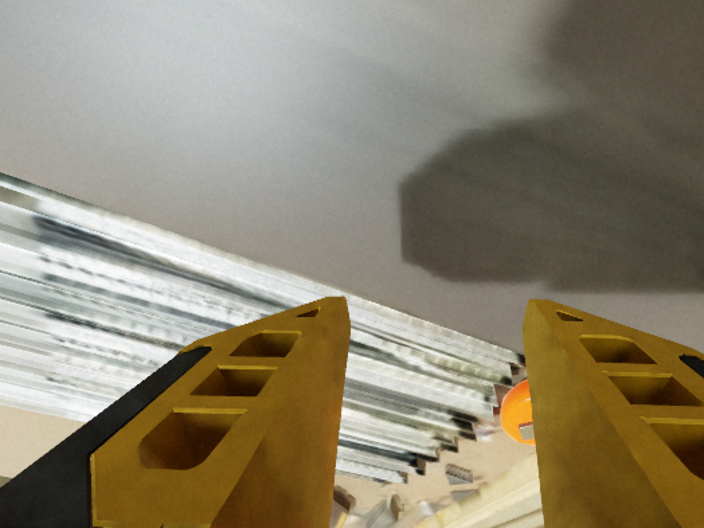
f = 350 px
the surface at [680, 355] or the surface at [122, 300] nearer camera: surface at [680, 355]
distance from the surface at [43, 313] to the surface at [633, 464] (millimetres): 286
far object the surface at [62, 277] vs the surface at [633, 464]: surface at [62, 277]
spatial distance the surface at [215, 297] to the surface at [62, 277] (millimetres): 81
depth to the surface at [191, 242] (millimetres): 183
